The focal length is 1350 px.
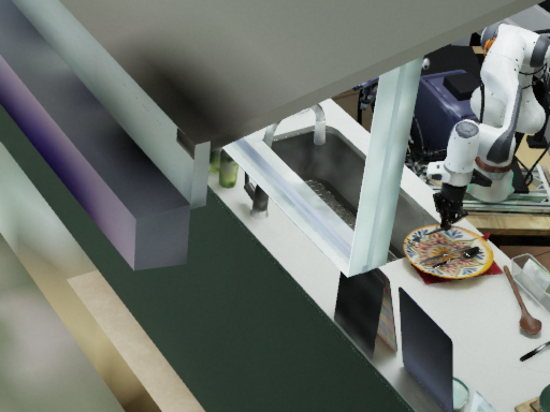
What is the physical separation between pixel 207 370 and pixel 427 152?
1082mm

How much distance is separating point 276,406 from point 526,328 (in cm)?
86.5

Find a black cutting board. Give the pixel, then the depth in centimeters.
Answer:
(351, 307), 369.6 centimeters

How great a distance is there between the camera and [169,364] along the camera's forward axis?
16.136ft

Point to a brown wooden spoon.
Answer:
(534, 323)

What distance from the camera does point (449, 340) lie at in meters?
3.324

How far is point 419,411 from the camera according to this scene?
11.605ft

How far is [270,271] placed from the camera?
159.52 inches

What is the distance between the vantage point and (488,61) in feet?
13.264

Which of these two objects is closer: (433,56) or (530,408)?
(530,408)

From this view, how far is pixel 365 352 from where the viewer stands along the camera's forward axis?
3.695m

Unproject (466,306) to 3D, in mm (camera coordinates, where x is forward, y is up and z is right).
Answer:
(3904, -290, 554)

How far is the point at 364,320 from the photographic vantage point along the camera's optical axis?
143.85 inches

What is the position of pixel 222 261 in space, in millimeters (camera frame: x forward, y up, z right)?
(4315, -177, -167)

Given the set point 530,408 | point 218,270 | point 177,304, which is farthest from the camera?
point 177,304

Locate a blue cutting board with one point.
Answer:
(425, 353)

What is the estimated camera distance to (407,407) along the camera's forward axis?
3566 mm

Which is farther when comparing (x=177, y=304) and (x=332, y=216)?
(x=177, y=304)

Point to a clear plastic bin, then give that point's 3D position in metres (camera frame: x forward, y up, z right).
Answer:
(544, 299), at (3.905, -0.272, 0.778)

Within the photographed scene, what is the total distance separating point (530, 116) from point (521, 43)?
1.273 ft

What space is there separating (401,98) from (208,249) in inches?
54.69
